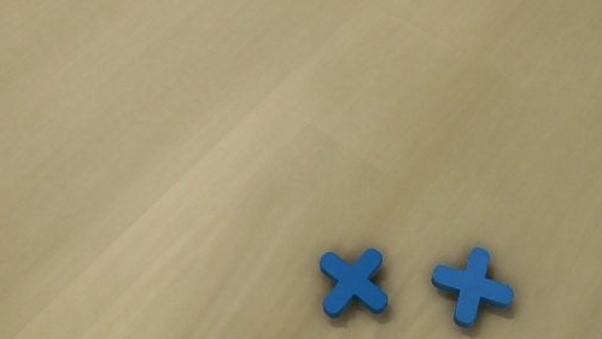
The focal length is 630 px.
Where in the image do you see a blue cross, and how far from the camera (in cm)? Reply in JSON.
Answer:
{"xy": [358, 274], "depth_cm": 36.6}

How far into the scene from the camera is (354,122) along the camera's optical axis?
430 millimetres

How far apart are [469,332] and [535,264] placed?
2.32 inches

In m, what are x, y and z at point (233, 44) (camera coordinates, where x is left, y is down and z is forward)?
(0.051, -0.095, 0.472)

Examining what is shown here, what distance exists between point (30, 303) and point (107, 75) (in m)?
0.169

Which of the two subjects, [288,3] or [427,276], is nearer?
[427,276]

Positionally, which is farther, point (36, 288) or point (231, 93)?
point (231, 93)

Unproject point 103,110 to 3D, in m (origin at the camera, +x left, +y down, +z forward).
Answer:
(0.138, -0.042, 0.449)

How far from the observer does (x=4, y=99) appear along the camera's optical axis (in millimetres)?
460

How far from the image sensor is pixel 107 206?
410 millimetres

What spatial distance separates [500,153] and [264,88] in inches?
6.69

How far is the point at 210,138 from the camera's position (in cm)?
43.1

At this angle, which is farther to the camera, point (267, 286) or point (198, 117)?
point (198, 117)

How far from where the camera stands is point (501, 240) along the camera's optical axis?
1.246 ft

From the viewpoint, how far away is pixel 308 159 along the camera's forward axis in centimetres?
41.8

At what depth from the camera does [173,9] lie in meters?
0.494

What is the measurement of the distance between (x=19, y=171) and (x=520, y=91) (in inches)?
13.60

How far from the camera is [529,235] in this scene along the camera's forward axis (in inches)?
14.95
